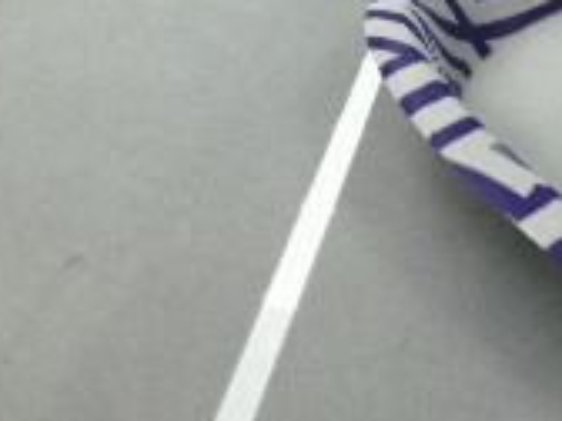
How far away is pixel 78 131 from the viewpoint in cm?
21.0

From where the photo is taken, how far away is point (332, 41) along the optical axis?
209mm

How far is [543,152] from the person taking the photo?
0.518ft

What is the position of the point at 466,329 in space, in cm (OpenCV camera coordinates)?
(4.4, 2.8, 14.5)

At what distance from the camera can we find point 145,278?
176mm

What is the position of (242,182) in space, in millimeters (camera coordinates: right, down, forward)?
(-8, -9, 185)

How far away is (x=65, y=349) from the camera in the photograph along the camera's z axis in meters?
0.172

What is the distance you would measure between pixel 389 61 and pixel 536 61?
70 mm

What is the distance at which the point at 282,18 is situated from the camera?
8.67 inches

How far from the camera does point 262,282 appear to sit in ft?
0.548

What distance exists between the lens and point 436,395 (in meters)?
0.140

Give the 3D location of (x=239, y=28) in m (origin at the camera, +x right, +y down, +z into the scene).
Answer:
(-0.012, -0.063, 0.222)

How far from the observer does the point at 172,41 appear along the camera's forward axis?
22.5cm

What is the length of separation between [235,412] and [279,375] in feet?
0.036
